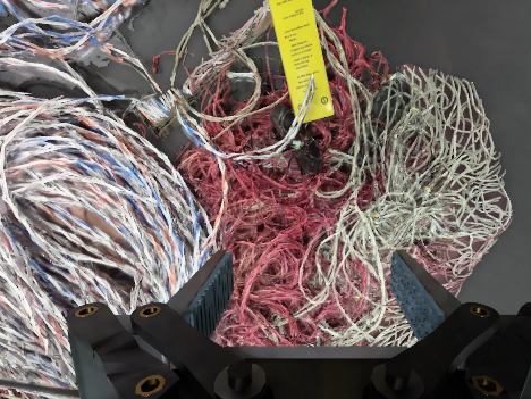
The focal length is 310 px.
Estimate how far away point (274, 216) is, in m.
0.292
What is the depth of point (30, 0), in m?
0.248
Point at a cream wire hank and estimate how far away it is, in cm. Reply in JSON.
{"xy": [466, 214], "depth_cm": 31.0}
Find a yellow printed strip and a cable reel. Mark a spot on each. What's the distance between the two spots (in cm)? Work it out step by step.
Yellow printed strip: pixel (305, 39), depth: about 23.5 cm
Cable reel: pixel (59, 393), depth: about 23.6 cm
Gap in the image plane: about 33.1 cm
Depth gap = 23.6 - 23.5 = 0.1 cm
Distance = sqrt(gap in the image plane^2 + depth gap^2) = sqrt(33.1^2 + 0.1^2) = 33.1 cm
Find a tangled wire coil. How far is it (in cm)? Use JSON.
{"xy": [62, 13], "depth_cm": 25.7}
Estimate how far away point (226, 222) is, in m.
0.284
